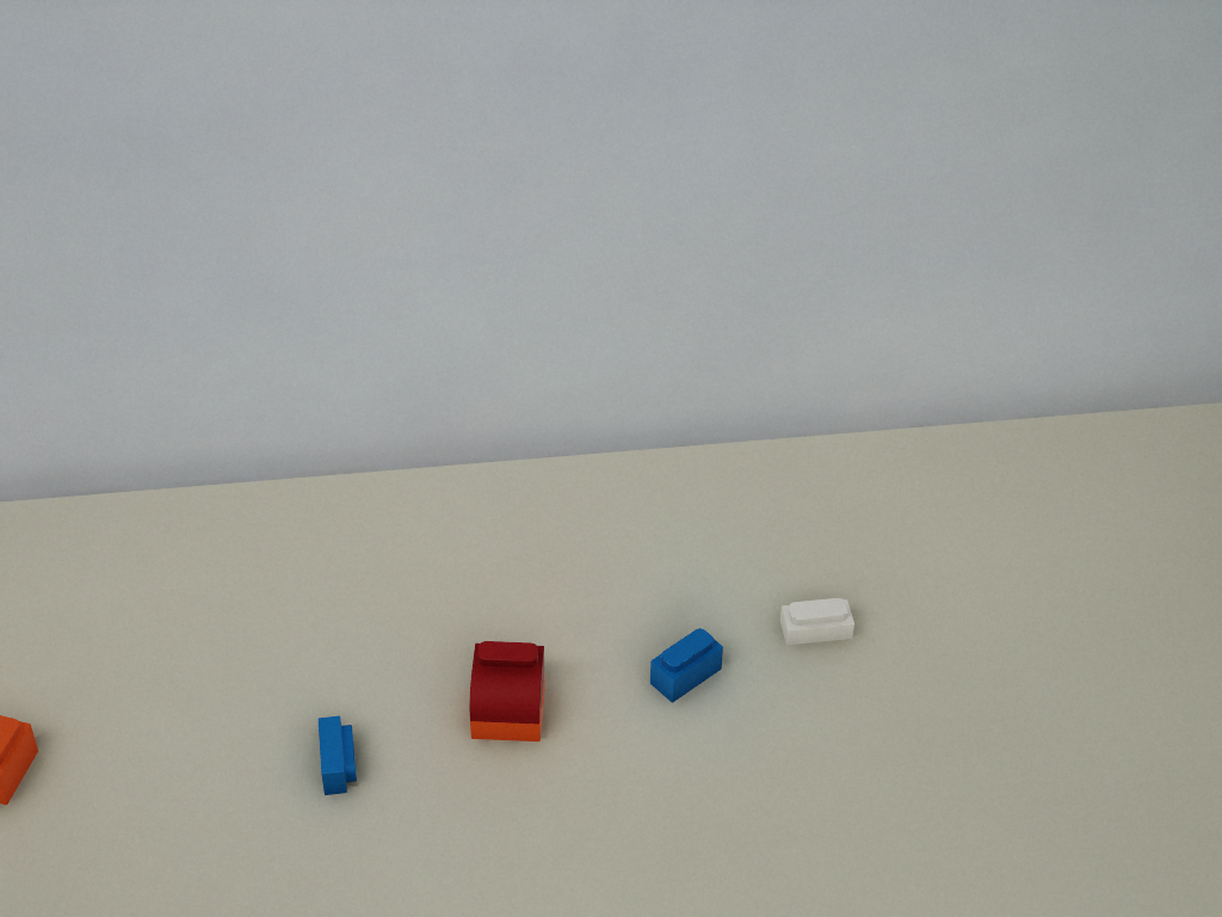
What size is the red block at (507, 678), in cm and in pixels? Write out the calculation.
Real span: about 4.4 cm
Opposite edges: (505, 740), (509, 642)
Span in the image = sqrt((509 - 505)^2 + (740 - 642)^2) = 98 px
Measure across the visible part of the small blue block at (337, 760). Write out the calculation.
Real span: about 3.4 cm
Opposite edges: (334, 716), (340, 793)
Span in the image = sqrt((340 - 334)^2 + (793 - 716)^2) = 77 px
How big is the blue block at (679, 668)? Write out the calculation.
Real span: about 3.5 cm
Opposite edges: (654, 686), (718, 642)
Span in the image = sqrt((718 - 654)^2 + (686 - 642)^2) = 78 px
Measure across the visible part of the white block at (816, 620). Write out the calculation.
Real span: about 3.3 cm
Opposite edges: (781, 624), (852, 617)
Span in the image = sqrt((852 - 781)^2 + (624 - 617)^2) = 71 px
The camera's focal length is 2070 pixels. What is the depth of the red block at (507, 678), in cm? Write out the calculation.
Distance from the camera = focal length * real span / span in the image = 2070 * 4.4 / 98 = 92.9 cm
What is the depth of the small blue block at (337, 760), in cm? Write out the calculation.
Distance from the camera = focal length * real span / span in the image = 2070 * 3.4 / 77 = 91.4 cm
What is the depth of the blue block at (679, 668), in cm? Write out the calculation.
Distance from the camera = focal length * real span / span in the image = 2070 * 3.5 / 78 = 92.9 cm
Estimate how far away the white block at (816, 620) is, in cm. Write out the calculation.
Distance from the camera = focal length * real span / span in the image = 2070 * 3.3 / 71 = 96.2 cm
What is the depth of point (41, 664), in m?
0.950
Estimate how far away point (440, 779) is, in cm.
90.5
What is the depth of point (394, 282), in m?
0.972
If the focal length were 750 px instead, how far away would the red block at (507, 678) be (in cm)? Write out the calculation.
Distance from the camera = focal length * real span / span in the image = 750 * 4.4 / 98 = 33.7 cm
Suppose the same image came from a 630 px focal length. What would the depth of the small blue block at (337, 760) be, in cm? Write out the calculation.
Distance from the camera = focal length * real span / span in the image = 630 * 3.4 / 77 = 27.8 cm
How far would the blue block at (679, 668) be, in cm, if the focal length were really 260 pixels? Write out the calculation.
Distance from the camera = focal length * real span / span in the image = 260 * 3.5 / 78 = 11.7 cm
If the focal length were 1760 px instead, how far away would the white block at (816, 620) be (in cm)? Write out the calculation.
Distance from the camera = focal length * real span / span in the image = 1760 * 3.3 / 71 = 81.8 cm
